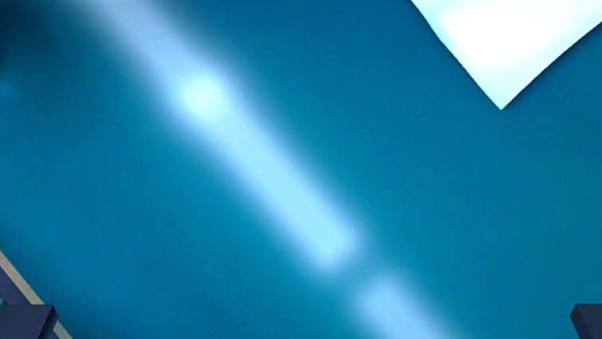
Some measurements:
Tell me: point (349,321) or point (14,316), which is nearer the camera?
Point (14,316).

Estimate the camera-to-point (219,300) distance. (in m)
0.25m.

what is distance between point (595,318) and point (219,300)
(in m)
0.20m.

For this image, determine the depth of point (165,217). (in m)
0.26m.

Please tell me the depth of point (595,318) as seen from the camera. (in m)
0.07m.

